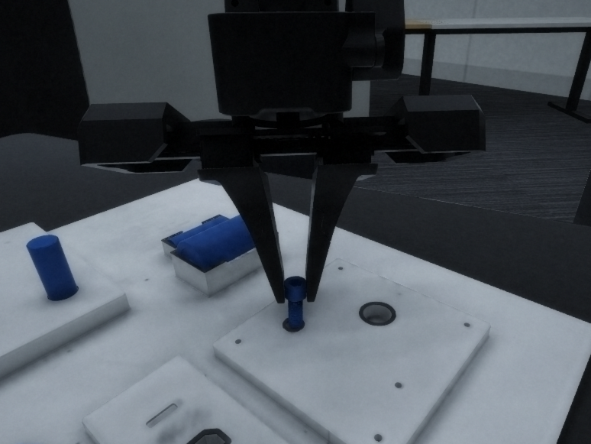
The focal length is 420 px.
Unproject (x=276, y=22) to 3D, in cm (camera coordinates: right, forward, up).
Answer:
(-0.6, 13.5, 6.2)

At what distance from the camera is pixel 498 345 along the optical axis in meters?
0.223

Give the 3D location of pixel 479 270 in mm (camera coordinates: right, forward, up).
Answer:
(136, 298, -35)

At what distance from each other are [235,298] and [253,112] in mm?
157

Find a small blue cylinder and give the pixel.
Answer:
(295, 291)

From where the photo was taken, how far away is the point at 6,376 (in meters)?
0.225

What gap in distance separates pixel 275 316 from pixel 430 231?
17.5 centimetres

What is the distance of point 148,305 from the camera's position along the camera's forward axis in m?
0.273

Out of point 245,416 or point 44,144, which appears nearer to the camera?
point 245,416

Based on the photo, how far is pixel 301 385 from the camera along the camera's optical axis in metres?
0.197

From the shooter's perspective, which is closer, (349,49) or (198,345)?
(349,49)

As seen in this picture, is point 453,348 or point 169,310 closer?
point 453,348

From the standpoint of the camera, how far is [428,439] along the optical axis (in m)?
0.177

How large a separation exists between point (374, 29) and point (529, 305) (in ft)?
0.660

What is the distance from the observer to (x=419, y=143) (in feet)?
0.623

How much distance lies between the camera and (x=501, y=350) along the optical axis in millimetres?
220

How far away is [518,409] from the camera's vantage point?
0.612ft

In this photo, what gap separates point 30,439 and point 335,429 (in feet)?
0.449
